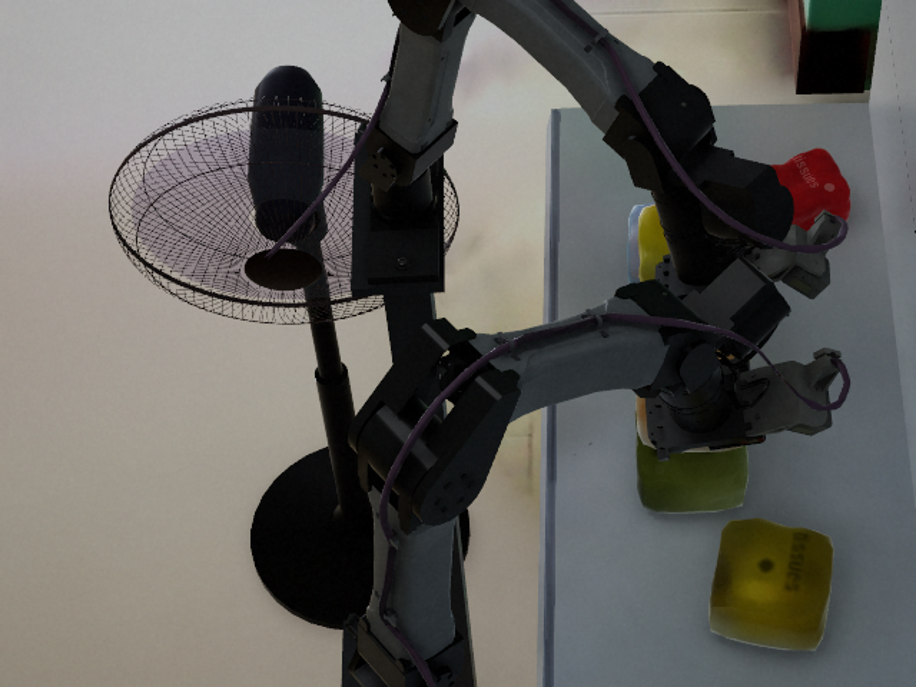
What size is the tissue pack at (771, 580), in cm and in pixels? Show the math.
True size ≈ 11.1 cm
Edges: (761, 646), (781, 525)
Size in the image = sqrt((781 - 761)^2 + (646 - 525)^2) = 123 px
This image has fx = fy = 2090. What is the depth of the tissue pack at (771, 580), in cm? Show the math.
Depth = focal length * true size / size in the image = 2090 * 11.1 / 123 = 188.6 cm
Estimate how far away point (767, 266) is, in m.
1.89
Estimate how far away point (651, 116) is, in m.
1.80
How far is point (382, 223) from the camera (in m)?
2.20
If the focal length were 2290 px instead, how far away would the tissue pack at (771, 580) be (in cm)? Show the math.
Depth = focal length * true size / size in the image = 2290 * 11.1 / 123 = 206.7 cm
